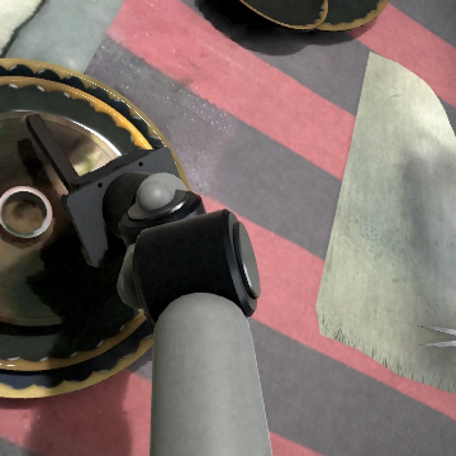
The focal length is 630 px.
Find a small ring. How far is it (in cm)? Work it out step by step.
Location: (44, 203)
Edge pixels: (2, 234), (42, 194)
Span in the image = sqrt((42 - 2)^2 + (234 - 194)^2) = 57 px
Real span: about 5.4 cm
Depth = focal length * real span / span in the image = 630 * 5.4 / 57 = 59.7 cm
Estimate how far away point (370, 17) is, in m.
0.888
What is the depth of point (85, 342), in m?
0.609
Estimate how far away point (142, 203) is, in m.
0.403
